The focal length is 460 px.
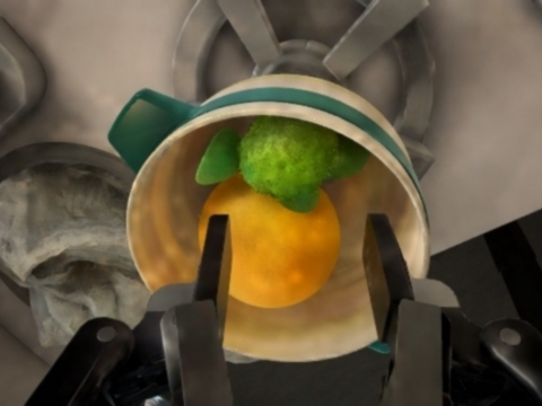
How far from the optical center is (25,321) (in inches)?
14.38

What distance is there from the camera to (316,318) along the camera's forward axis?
0.757ft

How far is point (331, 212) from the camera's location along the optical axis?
0.200m

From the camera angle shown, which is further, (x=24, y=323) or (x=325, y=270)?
(x=24, y=323)

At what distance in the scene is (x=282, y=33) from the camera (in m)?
0.224

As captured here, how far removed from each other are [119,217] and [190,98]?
0.108 metres

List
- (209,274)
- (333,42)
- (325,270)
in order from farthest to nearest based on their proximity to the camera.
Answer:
(333,42) → (325,270) → (209,274)

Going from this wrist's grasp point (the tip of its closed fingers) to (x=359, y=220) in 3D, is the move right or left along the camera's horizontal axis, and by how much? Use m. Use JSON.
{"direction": "right", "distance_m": 0.036}

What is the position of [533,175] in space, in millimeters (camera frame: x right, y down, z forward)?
(137, -14, 238)

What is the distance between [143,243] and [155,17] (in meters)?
0.114

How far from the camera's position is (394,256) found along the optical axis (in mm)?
133

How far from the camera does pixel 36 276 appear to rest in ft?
0.917

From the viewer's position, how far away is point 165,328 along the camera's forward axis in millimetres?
112

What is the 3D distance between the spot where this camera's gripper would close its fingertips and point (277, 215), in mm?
25

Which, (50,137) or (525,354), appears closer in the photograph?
(525,354)

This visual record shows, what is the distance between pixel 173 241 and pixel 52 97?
0.375 ft

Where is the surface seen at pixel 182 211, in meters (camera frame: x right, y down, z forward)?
(-0.046, 0.004, 0.242)

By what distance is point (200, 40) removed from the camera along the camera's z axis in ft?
0.725

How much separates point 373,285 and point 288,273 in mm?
49

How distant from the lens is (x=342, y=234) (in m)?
0.243

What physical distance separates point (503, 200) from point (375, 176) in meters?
0.080

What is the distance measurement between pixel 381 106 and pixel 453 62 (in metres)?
0.039

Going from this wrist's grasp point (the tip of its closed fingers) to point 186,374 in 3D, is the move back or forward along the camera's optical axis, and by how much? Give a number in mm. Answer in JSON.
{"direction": "back", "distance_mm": 63}

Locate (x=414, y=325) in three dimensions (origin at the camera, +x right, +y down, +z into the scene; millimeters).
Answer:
(33, 28, 104)

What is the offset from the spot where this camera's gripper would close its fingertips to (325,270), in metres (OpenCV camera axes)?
(0.014, 0.019, 0.037)

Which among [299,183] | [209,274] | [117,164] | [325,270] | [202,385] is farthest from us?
[117,164]
